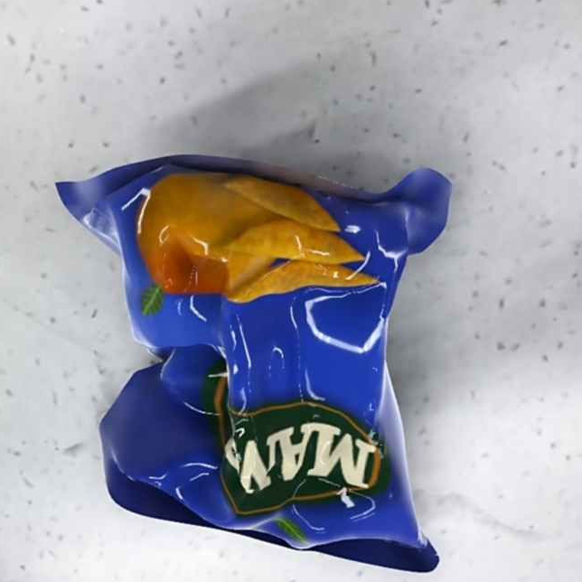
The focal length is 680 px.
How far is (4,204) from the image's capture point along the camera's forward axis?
9.38 inches

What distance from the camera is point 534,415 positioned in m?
0.24

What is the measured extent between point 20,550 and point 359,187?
7.10 inches

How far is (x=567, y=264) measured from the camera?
0.763 ft

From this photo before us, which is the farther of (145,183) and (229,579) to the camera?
(229,579)

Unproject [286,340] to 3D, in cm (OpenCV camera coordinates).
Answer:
(-0.1, 1.3, 17.3)

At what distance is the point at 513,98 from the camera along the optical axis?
0.751 ft

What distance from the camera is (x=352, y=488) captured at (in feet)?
0.64

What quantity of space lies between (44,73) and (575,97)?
18.0 cm

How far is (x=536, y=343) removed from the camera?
23.5 cm

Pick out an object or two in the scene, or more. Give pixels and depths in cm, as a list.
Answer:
- blue chip bag [320,267]: 16.7 cm

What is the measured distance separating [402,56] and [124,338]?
0.447ft

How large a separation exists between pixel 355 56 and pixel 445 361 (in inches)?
4.26

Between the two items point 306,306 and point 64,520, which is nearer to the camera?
point 306,306

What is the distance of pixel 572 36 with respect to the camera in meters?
0.23

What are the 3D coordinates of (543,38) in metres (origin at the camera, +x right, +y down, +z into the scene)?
(0.084, -0.084, 0.227)

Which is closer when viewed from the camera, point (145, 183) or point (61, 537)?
point (145, 183)

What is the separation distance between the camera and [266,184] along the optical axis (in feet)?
0.54
